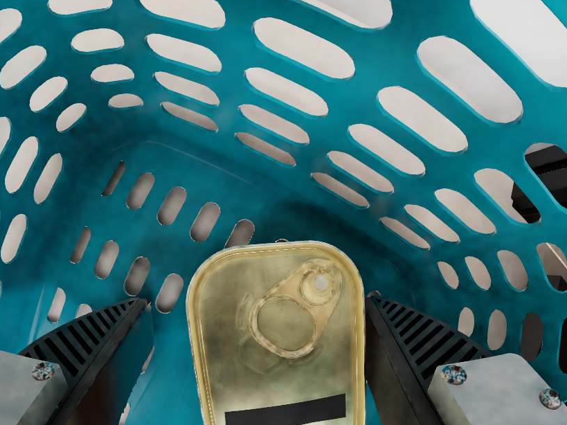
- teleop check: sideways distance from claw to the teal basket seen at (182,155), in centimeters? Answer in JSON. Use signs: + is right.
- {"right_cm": -3.5}
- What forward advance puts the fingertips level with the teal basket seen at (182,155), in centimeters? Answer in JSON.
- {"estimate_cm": 3.2}
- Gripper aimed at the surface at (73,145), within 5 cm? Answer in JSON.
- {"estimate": false}
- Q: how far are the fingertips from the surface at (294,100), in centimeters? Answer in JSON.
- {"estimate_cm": 11.4}
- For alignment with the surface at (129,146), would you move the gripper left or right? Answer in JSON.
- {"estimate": "left"}
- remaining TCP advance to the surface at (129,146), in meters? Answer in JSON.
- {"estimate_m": 0.030}
